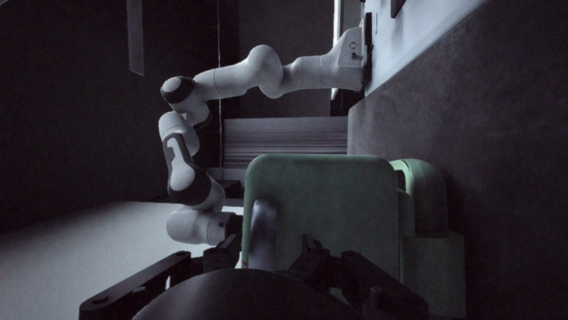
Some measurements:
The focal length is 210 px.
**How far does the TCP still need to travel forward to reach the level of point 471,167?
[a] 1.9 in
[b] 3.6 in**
a

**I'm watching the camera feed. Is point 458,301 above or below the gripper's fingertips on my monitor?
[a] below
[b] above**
a

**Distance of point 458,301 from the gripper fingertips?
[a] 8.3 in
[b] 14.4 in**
a

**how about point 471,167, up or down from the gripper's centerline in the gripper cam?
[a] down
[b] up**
b

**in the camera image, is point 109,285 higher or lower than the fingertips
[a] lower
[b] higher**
a

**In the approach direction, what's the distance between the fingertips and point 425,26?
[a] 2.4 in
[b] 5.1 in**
b

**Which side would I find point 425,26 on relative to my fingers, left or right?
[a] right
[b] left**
a

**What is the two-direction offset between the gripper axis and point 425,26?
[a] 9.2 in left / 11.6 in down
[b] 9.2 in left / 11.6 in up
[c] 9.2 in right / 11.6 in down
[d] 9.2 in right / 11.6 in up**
d

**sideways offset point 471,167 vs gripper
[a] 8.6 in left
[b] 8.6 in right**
b

